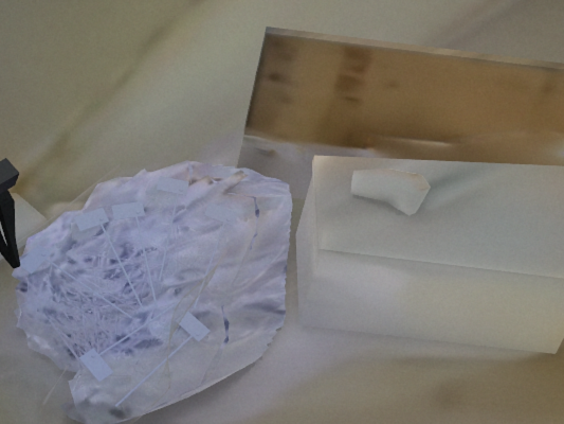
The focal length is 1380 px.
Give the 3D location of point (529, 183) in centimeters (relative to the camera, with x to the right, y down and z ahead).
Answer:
(31.7, -3.6, 177.0)

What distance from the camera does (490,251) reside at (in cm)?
167.3

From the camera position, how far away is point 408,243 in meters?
1.66

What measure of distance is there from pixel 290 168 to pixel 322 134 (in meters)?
0.07

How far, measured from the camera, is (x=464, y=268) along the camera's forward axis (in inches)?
65.03

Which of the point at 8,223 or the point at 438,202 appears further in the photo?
the point at 438,202

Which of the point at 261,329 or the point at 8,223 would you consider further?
the point at 261,329

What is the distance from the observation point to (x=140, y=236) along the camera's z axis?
1648mm

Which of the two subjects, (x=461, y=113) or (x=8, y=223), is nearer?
(x=8, y=223)

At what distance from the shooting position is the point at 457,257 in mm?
1657

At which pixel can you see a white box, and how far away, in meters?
[490, 317], 1.722 meters

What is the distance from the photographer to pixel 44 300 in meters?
1.60

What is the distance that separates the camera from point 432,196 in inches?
67.74

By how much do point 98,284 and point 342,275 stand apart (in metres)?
0.29

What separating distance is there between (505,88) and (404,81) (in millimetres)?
129

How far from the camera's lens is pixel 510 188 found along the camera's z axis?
5.766ft

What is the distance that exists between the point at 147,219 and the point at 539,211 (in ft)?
1.61

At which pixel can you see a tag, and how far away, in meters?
(119, 214), 1.660 meters

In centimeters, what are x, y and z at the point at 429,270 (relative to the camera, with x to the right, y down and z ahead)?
(17.6, 7.0, 165.7)
